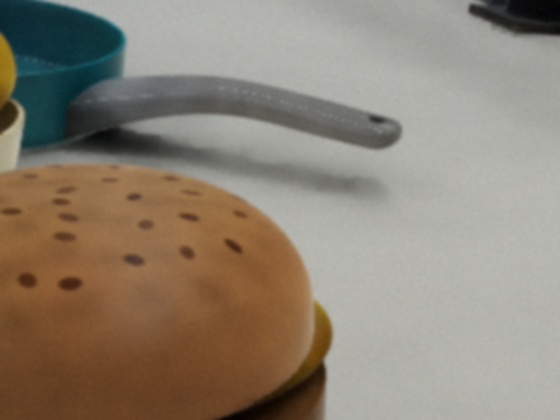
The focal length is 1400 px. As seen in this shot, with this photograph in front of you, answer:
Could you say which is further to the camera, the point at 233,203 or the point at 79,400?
the point at 233,203

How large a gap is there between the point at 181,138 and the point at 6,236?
27.8cm

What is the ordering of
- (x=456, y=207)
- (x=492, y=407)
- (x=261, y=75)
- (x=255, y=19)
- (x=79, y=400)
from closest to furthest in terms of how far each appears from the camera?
(x=79, y=400), (x=492, y=407), (x=456, y=207), (x=261, y=75), (x=255, y=19)

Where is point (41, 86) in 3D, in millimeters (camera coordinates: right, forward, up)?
(-71, 422, 37)

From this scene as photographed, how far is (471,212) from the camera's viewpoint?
40.0cm

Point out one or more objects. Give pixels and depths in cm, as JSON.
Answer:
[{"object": "toy burger top bun", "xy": [106, 270], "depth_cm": 17.2}]

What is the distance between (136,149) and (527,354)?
6.70 inches

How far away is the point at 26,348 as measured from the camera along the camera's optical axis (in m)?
0.165

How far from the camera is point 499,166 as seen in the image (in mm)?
444

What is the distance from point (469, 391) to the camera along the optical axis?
0.293m

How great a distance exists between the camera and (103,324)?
167 mm

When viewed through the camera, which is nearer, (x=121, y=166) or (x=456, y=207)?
(x=121, y=166)

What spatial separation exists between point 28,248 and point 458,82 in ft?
1.277

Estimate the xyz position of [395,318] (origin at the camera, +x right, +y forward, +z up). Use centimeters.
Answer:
(2.7, 32.6, -2.5)

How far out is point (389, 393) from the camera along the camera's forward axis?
29.0cm

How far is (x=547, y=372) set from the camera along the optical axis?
30.3 centimetres

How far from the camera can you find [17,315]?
0.167 meters

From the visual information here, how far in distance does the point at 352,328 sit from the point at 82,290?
0.515 feet
